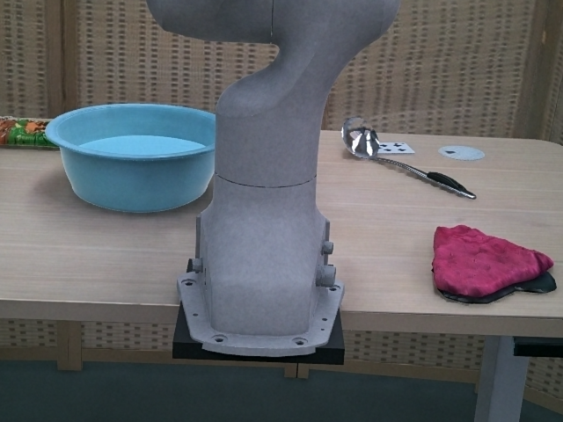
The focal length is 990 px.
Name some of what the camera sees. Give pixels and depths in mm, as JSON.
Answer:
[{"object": "ladle", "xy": [363, 136], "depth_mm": 1653}, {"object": "white round disc", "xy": [458, 153], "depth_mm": 1665}, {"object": "crinkled pink slab", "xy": [499, 268], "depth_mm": 1169}, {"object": "white playing card", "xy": [396, 148], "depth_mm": 1676}, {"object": "blue bowl", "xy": [145, 167], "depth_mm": 1302}]

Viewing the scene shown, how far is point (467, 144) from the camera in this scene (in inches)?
67.87

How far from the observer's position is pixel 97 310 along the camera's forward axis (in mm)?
1097

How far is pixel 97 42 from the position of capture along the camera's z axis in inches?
80.14

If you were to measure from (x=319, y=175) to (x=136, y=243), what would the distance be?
0.385 metres

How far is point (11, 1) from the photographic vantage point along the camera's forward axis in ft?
6.552

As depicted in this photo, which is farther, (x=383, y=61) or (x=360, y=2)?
(x=383, y=61)

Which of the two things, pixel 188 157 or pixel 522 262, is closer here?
pixel 522 262

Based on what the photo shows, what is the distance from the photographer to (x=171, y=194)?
1341 millimetres

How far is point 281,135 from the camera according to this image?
99.2cm

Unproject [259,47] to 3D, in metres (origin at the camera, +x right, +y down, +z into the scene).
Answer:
(-0.046, -0.338, 2.046)

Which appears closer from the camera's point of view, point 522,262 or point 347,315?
point 347,315

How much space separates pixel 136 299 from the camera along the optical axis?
43.43 inches

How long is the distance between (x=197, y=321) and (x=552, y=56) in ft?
4.146

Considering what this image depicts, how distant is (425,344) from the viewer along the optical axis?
2.270 metres

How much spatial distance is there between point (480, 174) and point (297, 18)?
2.310 feet

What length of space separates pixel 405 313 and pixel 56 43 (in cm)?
119.5

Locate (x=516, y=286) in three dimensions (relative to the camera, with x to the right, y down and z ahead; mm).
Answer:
(278, 89, 1168)
